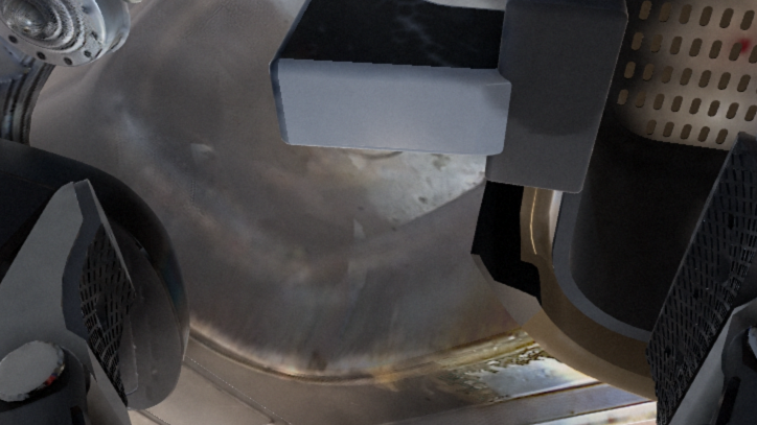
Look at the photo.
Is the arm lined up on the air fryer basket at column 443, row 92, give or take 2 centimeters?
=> Yes
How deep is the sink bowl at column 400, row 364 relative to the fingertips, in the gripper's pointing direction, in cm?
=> About 15 centimeters along the axis.
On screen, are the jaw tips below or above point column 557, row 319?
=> The jaw tips appear above point column 557, row 319 in the shot.
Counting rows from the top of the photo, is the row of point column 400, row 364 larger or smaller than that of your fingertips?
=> The row number is larger for point column 400, row 364.
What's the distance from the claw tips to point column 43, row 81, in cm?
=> Roughly 35 centimeters.
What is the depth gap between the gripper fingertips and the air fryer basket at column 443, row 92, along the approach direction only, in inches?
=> Approximately 1 inch.
